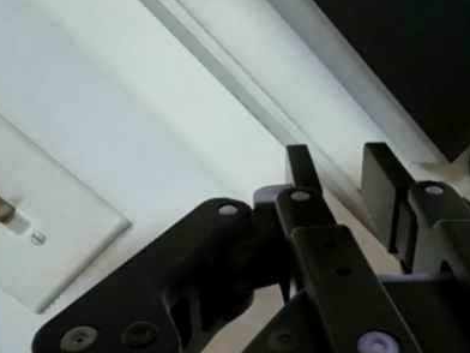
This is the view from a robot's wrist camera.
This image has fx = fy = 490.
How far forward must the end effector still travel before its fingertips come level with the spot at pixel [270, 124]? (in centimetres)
8 cm
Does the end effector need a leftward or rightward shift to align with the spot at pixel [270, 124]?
Left
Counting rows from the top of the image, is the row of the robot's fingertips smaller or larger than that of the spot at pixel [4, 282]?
Smaller
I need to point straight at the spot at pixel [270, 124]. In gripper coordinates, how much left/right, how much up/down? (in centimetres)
Left by 2 cm, then down by 1 cm
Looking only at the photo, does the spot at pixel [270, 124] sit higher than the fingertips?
Yes
